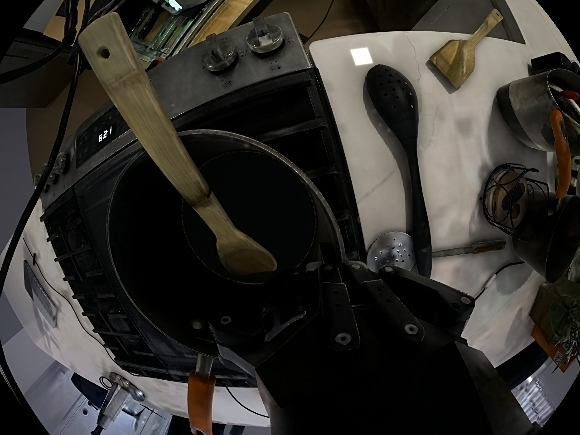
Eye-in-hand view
How distant is the wooden cooking spoon at x=160, y=132 from the pan at x=538, y=249? Use a full sentence.
Answer: The direct distance between the pan at x=538, y=249 and the wooden cooking spoon at x=160, y=132 works out to 518 mm.
Determine whether the pan at x=538, y=249 is positioned at a distance of less than 120 mm from the camera. Return a boolean.
Answer: False
Could you estimate how far the range knob at x=212, y=61 is from the camera? Use a full sentence.
Answer: The z-distance from the camera to the range knob at x=212, y=61 is 242 mm.
Quick one: how much further out is the wooden spatula at x=458, y=52 than the wooden cooking spoon at x=160, y=132? Use a full sentence.
Answer: Depth-wise, the wooden spatula at x=458, y=52 exceeds the wooden cooking spoon at x=160, y=132 by 108 mm.
